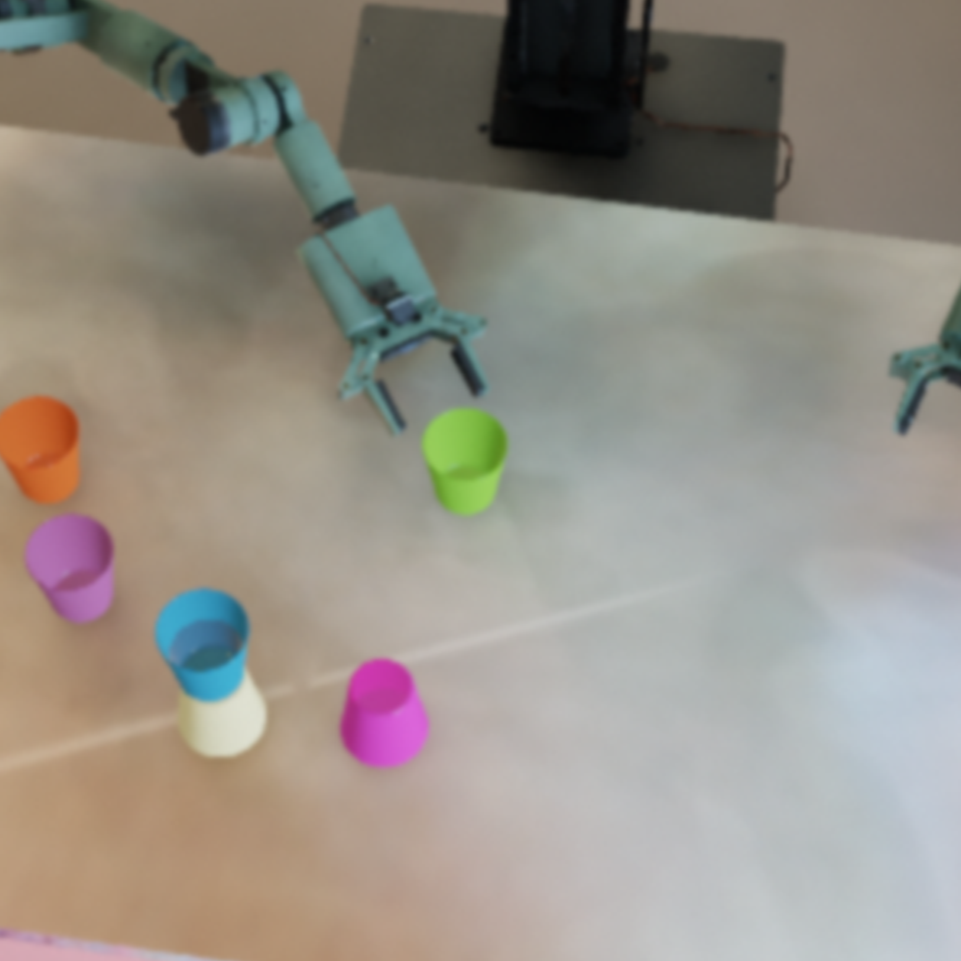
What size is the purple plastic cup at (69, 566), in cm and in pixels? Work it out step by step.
True size ≈ 9.5 cm
Edge pixels: (69, 513), (69, 619)
Apparent size = 619 - 513 = 106 px
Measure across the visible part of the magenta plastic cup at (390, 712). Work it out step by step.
True size ≈ 7.0 cm
Edge pixels: (344, 712), (424, 712)
Apparent size = 424 - 344 = 80 px
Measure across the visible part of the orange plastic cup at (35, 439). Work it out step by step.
True size ≈ 9.7 cm
Edge pixels: (35, 396), (35, 502)
Apparent size = 502 - 396 = 106 px
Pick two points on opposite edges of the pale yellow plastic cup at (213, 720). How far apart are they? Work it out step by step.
True size ≈ 7.7 cm
Edge pixels: (181, 734), (262, 700)
Apparent size = √((262 - 181)² + (734 - 700)²) = 88 px
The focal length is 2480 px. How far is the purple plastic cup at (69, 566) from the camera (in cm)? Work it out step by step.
Distance = focal length · true size / apparent size = 2480 · 9.5 / 106 = 222.3 cm
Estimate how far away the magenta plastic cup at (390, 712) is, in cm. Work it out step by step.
Distance = focal length · true size / apparent size = 2480 · 7.0 / 80 = 217.0 cm
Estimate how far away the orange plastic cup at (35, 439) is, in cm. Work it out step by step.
Distance = focal length · true size / apparent size = 2480 · 9.7 / 106 = 226.9 cm
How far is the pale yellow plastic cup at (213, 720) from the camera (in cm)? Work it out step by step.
Distance = focal length · true size / apparent size = 2480 · 7.7 / 88 = 217.0 cm
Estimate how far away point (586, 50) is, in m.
2.937
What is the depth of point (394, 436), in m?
2.271
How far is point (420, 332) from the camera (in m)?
2.276
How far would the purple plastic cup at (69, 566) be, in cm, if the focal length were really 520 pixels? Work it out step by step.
Distance = focal length · true size / apparent size = 520 · 9.5 / 106 = 46.6 cm
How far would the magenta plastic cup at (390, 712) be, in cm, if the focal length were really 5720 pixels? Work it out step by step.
Distance = focal length · true size / apparent size = 5720 · 7.0 / 80 = 500.5 cm
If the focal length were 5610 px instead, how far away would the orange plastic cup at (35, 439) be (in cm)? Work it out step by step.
Distance = focal length · true size / apparent size = 5610 · 9.7 / 106 = 513.4 cm
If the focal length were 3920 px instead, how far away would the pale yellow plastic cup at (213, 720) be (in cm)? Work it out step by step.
Distance = focal length · true size / apparent size = 3920 · 7.7 / 88 = 343.0 cm
